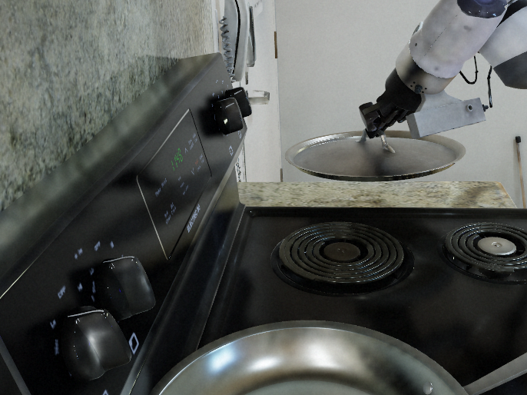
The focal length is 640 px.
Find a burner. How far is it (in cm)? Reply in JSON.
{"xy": [315, 271], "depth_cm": 91.4}
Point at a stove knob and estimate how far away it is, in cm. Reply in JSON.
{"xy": [117, 279], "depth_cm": 49.0}
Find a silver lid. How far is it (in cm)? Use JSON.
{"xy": [312, 154], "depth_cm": 114.1}
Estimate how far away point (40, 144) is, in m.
0.567
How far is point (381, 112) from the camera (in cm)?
104.4
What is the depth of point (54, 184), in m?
0.548
